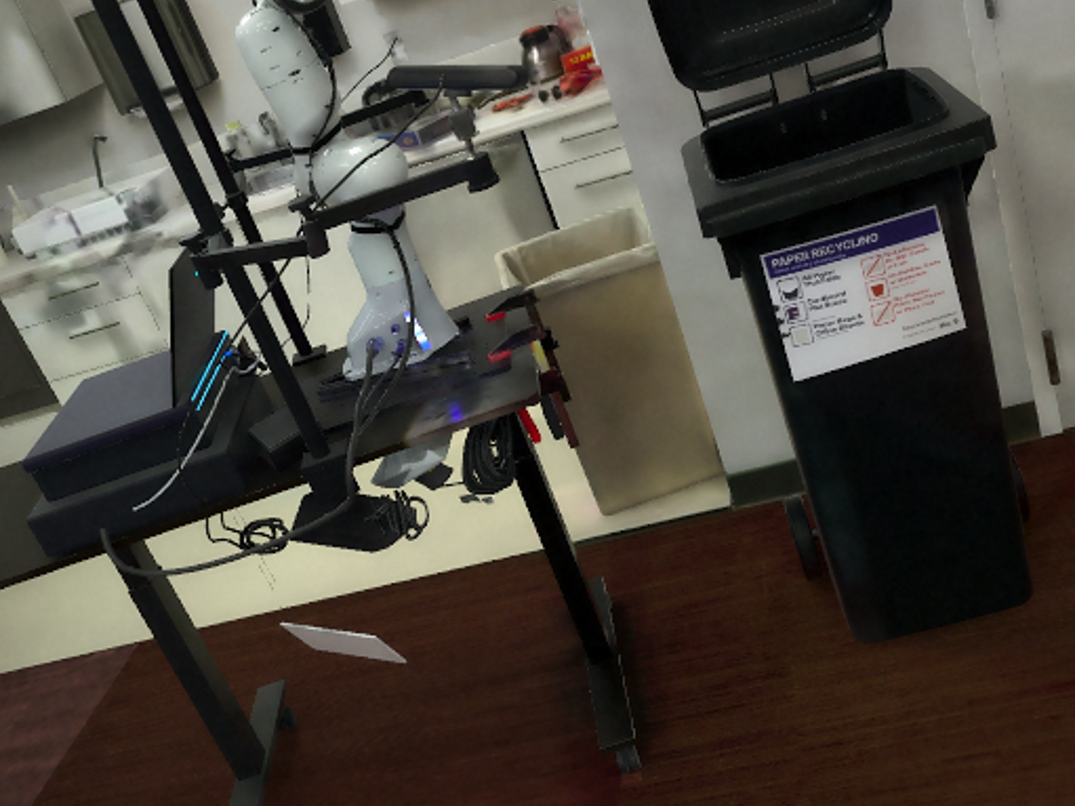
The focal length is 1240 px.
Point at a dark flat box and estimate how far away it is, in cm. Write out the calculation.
Location: (89, 506)
Opposite edges: (97, 450), (125, 530)
Apparent span = sqrt((125 - 97)**2 + (530 - 450)**2) = 85 px
Physical span ~ 13.9 cm
Distance from the camera = focal length * physical span / apparent span = 1240 * 13.9 / 85 = 202.8 cm
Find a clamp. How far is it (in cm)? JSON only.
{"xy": [552, 384], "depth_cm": 221.8}
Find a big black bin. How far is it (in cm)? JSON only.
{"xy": [914, 426], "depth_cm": 224.4}
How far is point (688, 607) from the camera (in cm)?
280.9
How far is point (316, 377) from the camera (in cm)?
242.7
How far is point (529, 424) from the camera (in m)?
2.25
